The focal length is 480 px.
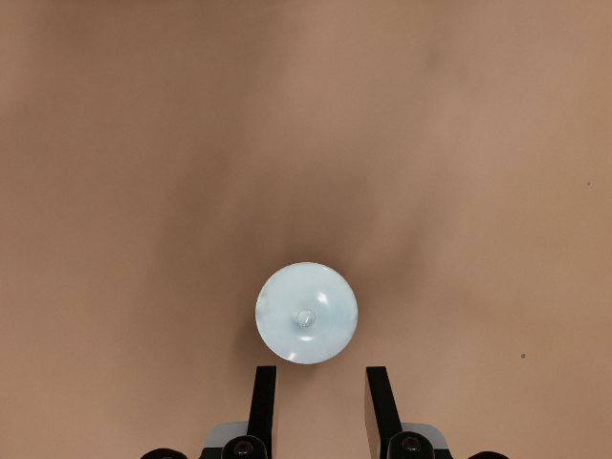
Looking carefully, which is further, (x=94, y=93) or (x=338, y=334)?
(x=94, y=93)

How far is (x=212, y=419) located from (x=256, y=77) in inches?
7.88

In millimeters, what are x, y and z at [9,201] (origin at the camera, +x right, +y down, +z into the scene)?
(-171, -16, 277)

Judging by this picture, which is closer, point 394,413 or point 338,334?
point 394,413

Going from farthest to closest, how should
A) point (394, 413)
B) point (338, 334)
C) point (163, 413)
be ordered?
point (163, 413) → point (338, 334) → point (394, 413)

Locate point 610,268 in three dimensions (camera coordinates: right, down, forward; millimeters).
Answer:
(173, 22, 274)

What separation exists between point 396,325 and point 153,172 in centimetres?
16.5

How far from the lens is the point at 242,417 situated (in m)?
0.287

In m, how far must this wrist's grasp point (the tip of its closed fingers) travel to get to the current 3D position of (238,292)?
0.116

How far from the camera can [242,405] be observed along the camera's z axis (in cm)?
28.6

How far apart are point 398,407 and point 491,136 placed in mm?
165

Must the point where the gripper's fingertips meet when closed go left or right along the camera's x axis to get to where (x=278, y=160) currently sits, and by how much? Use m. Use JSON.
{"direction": "left", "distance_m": 0.021}

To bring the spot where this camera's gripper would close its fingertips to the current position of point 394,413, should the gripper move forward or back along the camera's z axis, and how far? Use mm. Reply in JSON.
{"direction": "back", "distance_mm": 29}

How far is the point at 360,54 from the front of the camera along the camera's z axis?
0.872 feet

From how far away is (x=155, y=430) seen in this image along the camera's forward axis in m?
0.288

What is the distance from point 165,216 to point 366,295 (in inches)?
4.88

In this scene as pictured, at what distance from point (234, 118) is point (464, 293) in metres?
0.164

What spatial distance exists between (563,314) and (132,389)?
0.838 ft

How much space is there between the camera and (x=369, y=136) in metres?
0.270

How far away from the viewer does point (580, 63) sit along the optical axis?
264mm

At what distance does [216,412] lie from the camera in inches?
11.28

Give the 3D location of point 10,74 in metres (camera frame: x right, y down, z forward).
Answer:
(-0.166, -0.087, 0.270)

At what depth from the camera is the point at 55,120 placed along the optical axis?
27.2 centimetres

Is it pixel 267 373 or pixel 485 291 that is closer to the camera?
pixel 267 373

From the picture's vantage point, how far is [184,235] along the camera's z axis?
27.7 centimetres

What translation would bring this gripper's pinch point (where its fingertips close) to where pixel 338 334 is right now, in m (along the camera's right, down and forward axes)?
(0.011, -0.005, 0.064)

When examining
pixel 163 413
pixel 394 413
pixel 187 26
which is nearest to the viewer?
pixel 394 413
